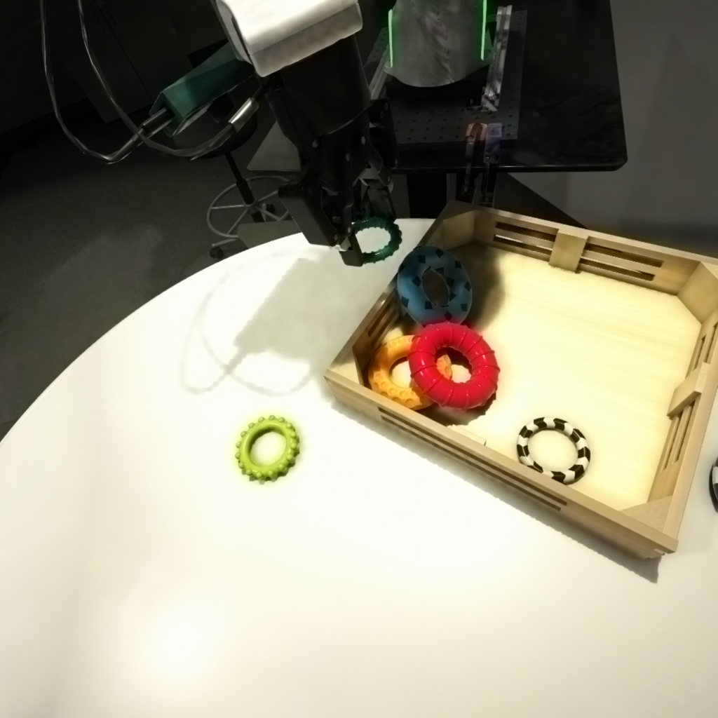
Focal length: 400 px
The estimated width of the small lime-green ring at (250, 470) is 6 cm.
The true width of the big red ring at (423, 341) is 9 cm.
